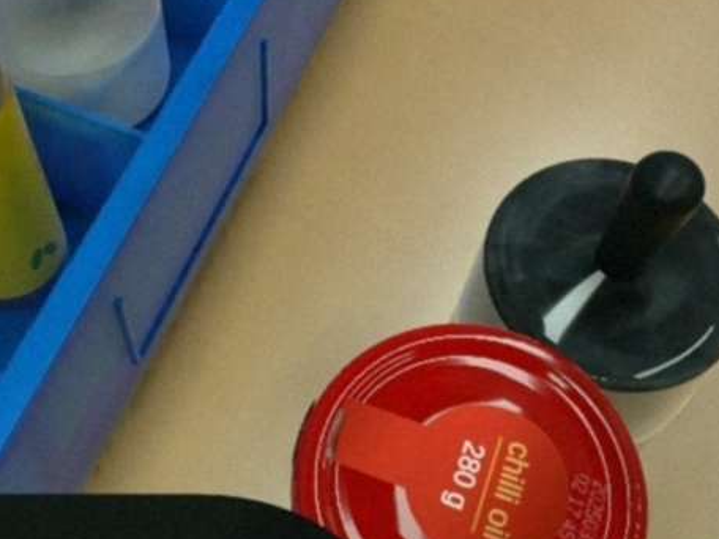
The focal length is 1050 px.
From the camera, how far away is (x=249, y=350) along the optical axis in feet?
1.154

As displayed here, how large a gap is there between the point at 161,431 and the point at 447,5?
21.1cm

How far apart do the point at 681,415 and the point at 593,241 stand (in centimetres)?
12.8

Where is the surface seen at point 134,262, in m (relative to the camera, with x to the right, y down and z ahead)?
(-0.063, -0.002, 0.290)

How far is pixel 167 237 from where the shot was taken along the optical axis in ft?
1.019

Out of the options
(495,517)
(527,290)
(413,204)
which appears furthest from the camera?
(413,204)

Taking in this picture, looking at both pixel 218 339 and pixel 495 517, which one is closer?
pixel 495 517

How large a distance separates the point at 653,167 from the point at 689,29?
242 millimetres

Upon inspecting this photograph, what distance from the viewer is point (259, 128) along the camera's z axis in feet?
1.201

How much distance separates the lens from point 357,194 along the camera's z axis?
15.09 inches

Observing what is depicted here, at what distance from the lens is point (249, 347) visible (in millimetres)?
352

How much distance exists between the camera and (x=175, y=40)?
15.83 inches

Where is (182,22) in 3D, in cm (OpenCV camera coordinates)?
(-6.8, -9.4, 39.5)

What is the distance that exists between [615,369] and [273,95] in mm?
182

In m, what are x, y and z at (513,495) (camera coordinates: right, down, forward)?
(0.028, 0.041, 0.194)

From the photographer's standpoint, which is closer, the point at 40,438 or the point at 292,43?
the point at 40,438

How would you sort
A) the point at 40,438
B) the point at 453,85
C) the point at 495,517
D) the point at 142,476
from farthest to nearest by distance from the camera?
the point at 453,85 > the point at 142,476 > the point at 40,438 > the point at 495,517

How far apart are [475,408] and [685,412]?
17.4 cm

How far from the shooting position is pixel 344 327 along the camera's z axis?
35.8 cm

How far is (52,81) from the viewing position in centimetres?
34.2

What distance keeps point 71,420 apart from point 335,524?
0.122m

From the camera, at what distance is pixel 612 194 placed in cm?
25.6

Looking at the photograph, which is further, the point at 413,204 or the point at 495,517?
the point at 413,204
